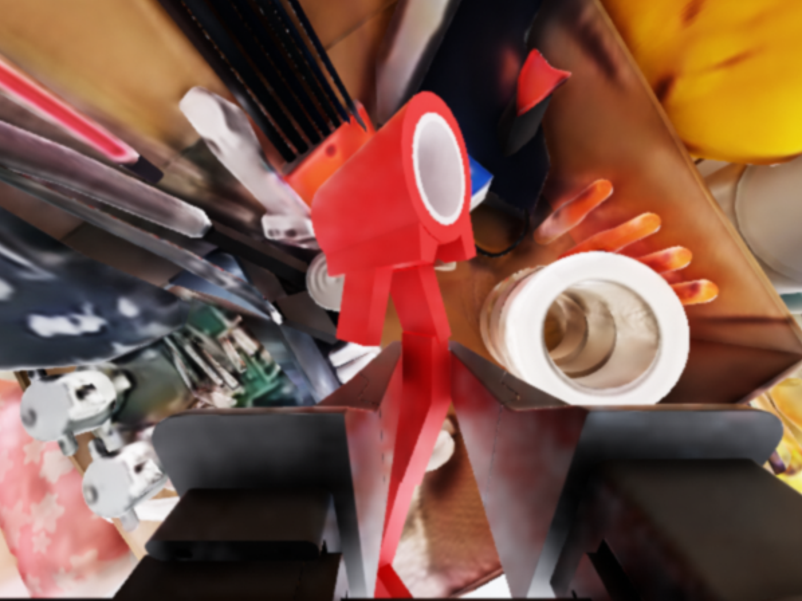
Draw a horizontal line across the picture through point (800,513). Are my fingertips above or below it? above
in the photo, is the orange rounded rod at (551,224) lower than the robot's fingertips no
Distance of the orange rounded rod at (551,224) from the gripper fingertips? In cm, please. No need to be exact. 12
